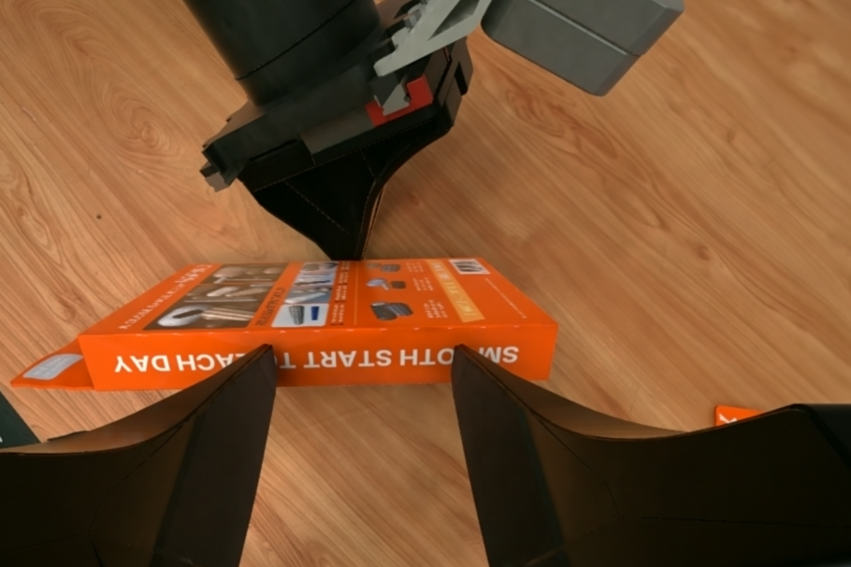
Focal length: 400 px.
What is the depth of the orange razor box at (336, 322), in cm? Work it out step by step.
Physical size ≈ 17.0 cm
Edge pixels: (86, 329), (551, 317)
Size in the image = √((551 − 86)² + (329 − 317)²) = 465 px
Distance = focal length × physical size ÷ size in the image = 400 × 17.0 ÷ 465 = 14.6 cm
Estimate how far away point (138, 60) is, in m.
0.267
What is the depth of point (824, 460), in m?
0.030
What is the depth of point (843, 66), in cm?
26.9
